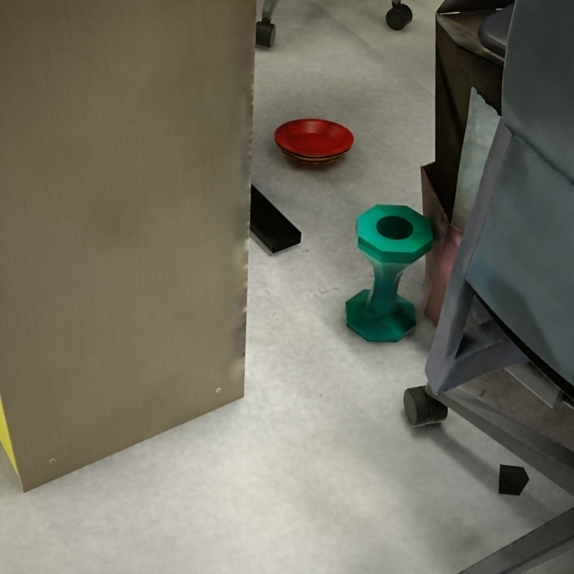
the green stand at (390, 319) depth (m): 1.7
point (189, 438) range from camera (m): 1.5
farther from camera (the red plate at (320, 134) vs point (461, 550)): red plate at (320, 134)
